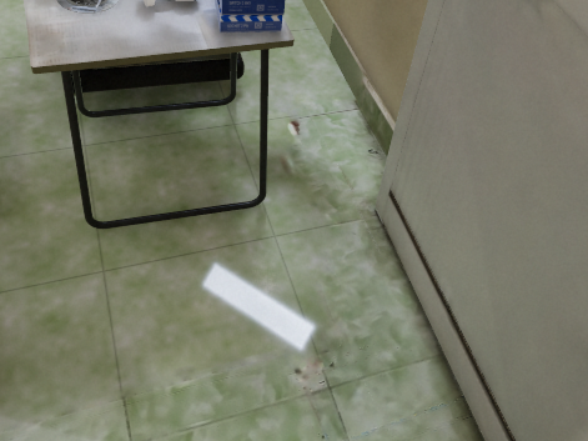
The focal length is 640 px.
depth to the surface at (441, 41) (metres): 1.175
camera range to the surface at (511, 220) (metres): 1.059
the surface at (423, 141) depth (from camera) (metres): 1.324
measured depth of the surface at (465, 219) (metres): 1.213
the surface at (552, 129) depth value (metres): 0.912
